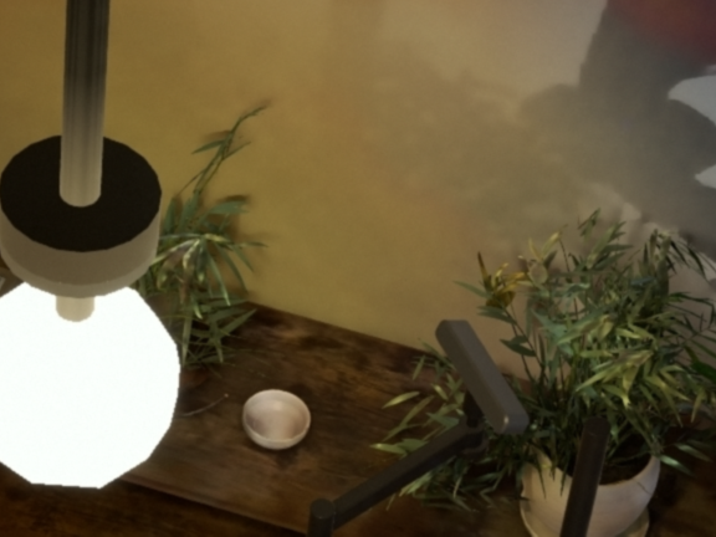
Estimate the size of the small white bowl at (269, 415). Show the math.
Physical size ≈ 9.2 cm
Edge pixels: (242, 419), (310, 419)
Size in the image = 310 - 242 = 68 px
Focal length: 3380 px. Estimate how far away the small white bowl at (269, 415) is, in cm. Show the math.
Depth = focal length * physical size / size in the image = 3380 * 9.2 / 68 = 457.3 cm
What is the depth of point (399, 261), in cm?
460.3
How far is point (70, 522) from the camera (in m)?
4.806
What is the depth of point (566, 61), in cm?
425.5
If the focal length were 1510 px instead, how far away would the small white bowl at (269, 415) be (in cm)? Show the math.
Depth = focal length * physical size / size in the image = 1510 * 9.2 / 68 = 204.3 cm
